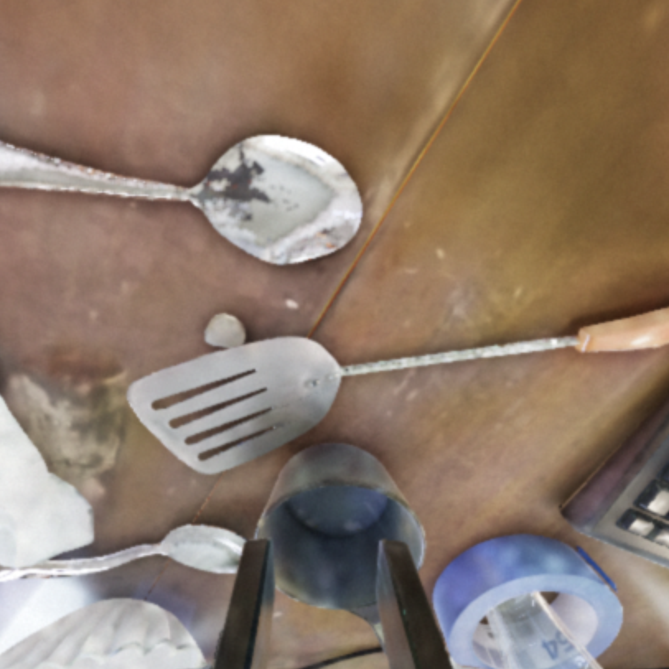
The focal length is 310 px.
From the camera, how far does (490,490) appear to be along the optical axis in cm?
19.3

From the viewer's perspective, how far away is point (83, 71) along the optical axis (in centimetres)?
12.4

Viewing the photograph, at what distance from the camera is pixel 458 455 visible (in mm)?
184

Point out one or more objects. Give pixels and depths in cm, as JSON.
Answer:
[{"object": "black cable", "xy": [363, 653], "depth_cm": 22.4}, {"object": "small off-white chip", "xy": [218, 335], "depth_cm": 14.8}, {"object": "metal spoon", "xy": [266, 201], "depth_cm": 13.8}, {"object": "slotted spatula", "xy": [307, 378], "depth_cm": 15.3}]

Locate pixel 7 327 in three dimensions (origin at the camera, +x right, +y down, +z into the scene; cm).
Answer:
(-16.4, -0.3, 14.4)

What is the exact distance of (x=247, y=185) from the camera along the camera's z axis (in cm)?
13.5

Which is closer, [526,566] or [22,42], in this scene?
[22,42]

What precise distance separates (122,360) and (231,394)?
0.067 metres

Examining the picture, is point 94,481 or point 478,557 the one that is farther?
point 478,557

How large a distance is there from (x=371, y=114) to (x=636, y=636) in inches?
16.01

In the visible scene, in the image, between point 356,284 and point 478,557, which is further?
point 478,557

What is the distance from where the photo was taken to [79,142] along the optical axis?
129mm

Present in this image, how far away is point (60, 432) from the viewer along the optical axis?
16.0cm

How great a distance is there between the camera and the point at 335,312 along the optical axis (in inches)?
6.15

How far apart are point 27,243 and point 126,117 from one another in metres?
0.072

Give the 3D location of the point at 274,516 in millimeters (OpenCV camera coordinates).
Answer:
(-35, 104, 165)

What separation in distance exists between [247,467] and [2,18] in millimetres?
216

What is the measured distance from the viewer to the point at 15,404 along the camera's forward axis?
0.504 feet
